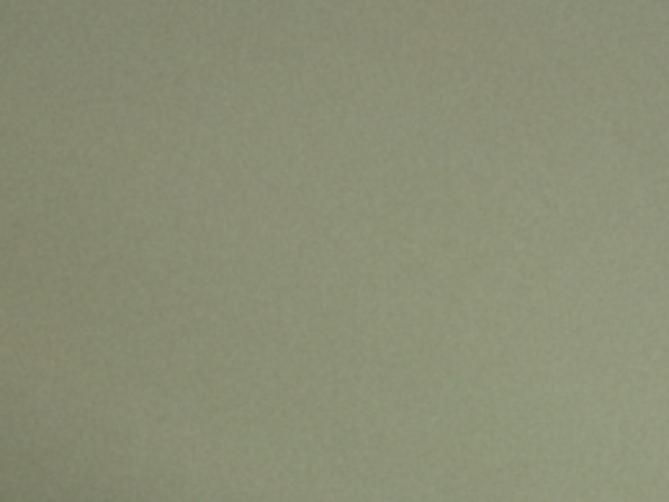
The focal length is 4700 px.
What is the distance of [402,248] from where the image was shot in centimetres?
30.2

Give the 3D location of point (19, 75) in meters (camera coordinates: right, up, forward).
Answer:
(-0.020, 0.011, 0.295)

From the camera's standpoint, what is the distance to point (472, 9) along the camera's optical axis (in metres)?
0.26

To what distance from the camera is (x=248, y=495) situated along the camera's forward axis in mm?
379

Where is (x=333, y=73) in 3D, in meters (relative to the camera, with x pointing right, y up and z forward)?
(0.000, 0.010, 0.274)

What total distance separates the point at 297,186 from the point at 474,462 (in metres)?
0.05

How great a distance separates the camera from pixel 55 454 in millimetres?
389

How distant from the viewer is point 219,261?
31.9cm

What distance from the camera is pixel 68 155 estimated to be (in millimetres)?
308

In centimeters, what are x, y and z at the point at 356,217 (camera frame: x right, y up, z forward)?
(0.1, 0.2, 29.9)

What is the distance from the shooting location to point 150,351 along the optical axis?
13.67 inches

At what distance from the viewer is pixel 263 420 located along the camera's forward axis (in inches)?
13.98

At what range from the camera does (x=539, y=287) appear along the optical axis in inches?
11.79
